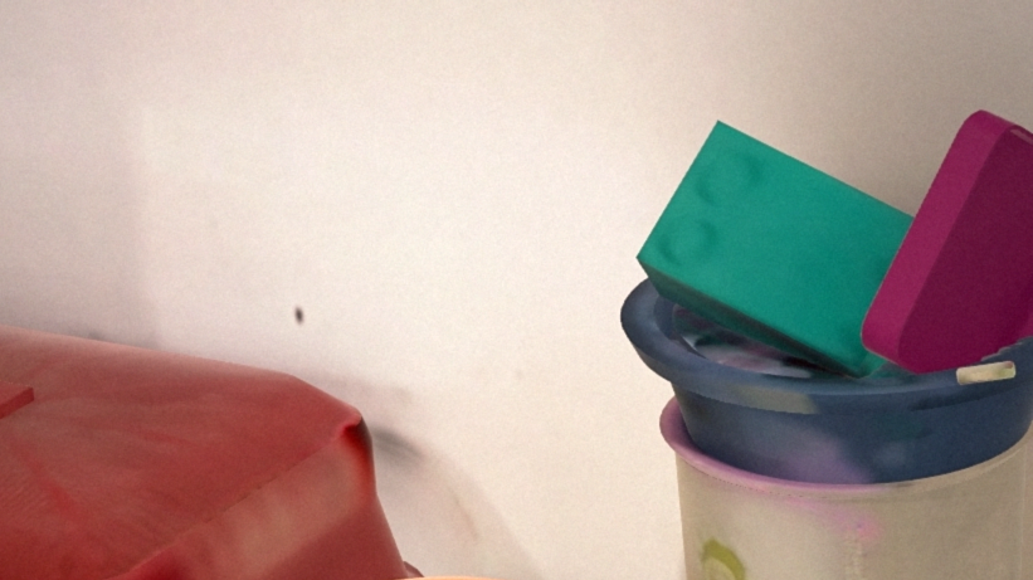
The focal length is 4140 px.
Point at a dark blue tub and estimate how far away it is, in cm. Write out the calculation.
Location: (954, 429)
Edge pixels: (649, 368), (1027, 430)
Size in pixels = √((1027 - 649)² + (430 - 368)²) = 383 px
Actual size ≈ 19.5 cm
Depth = focal length · actual size / size in pixels = 4140 · 19.5 / 383 = 210.8 cm
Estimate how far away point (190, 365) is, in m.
2.497
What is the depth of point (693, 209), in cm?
209.6
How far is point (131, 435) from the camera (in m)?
2.385
